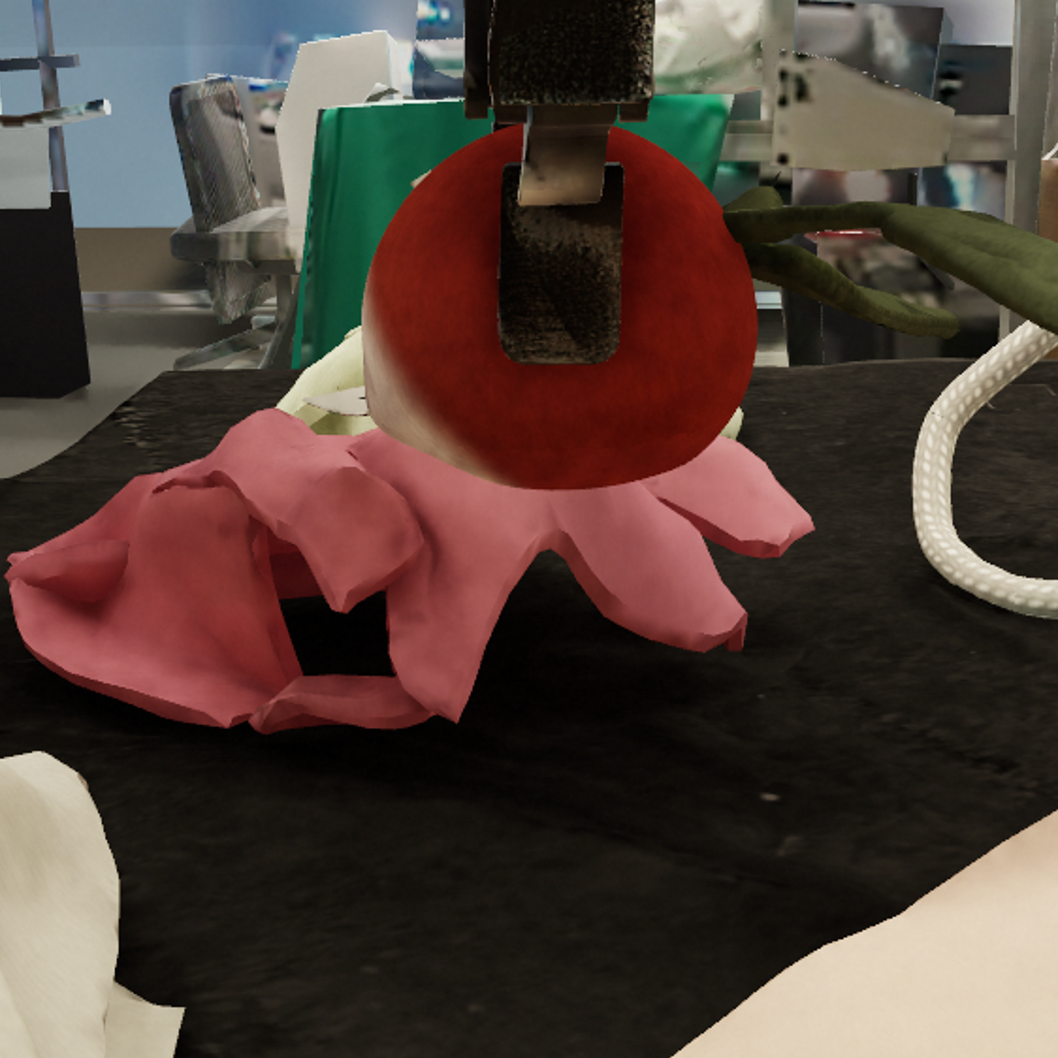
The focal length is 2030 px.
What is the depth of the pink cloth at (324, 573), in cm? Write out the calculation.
True size ≈ 20.5 cm
Endpoints: (11, 554), (735, 600)
Size in pixels = sqrt((735 - 11)^2 + (600 - 554)^2) = 725 px
Distance from the camera = focal length * true size / size in pixels = 2030 * 20.5 / 725 = 57.4 cm
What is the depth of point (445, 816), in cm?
48.3
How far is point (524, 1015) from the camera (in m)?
0.403
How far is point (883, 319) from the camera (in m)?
0.441
